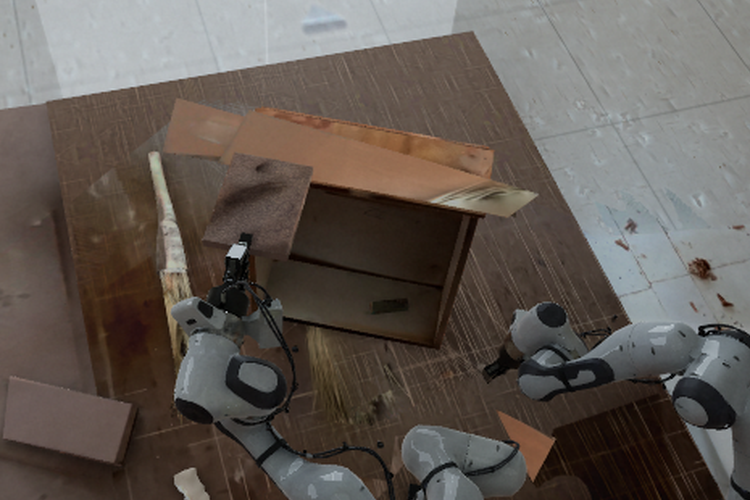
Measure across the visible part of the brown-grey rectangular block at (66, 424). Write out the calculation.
Real size: about 15.4 cm
Endpoints: (60, 452), (75, 390)
Size in pixels = sqrt((75 - 60)^2 + (452 - 390)^2) = 64 px
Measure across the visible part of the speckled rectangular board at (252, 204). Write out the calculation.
Real size: about 16.1 cm
Endpoints: (218, 195), (299, 218)
Size in pixels = sqrt((299 - 218)^2 + (218 - 195)^2) = 84 px
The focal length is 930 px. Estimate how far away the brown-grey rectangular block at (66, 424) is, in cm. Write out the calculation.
Distance = focal length * real size / size in pixels = 930 * 15.4 / 64 = 223.8 cm
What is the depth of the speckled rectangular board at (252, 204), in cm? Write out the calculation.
Distance = focal length * real size / size in pixels = 930 * 16.1 / 84 = 178.3 cm
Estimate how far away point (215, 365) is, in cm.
151.9
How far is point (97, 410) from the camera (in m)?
2.239
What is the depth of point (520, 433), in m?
2.315
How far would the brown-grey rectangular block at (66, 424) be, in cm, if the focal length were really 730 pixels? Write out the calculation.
Distance = focal length * real size / size in pixels = 730 * 15.4 / 64 = 175.7 cm
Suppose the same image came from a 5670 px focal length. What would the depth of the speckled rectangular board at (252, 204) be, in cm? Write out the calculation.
Distance = focal length * real size / size in pixels = 5670 * 16.1 / 84 = 1086.8 cm
